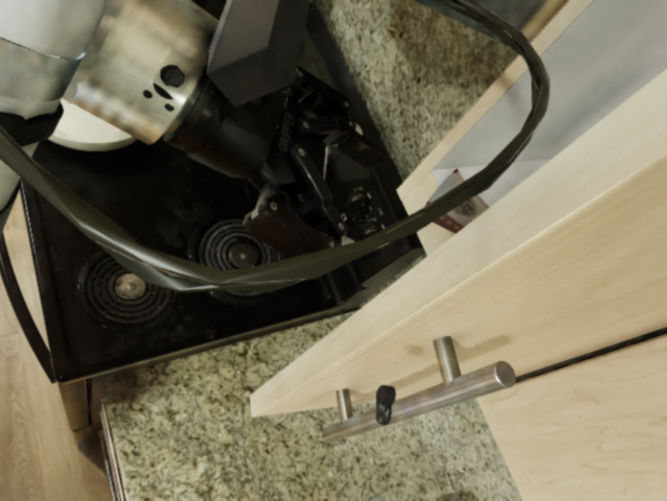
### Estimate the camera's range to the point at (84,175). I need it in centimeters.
About 100.7cm

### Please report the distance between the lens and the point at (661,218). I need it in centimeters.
About 14.6cm

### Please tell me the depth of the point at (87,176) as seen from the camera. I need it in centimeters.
About 100.8cm

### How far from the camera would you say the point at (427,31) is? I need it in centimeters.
About 88.2cm

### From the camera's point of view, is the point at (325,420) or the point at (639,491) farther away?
The point at (325,420)

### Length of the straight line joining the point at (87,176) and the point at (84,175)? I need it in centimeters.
About 0.4cm

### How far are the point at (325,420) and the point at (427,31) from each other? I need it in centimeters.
About 80.6cm

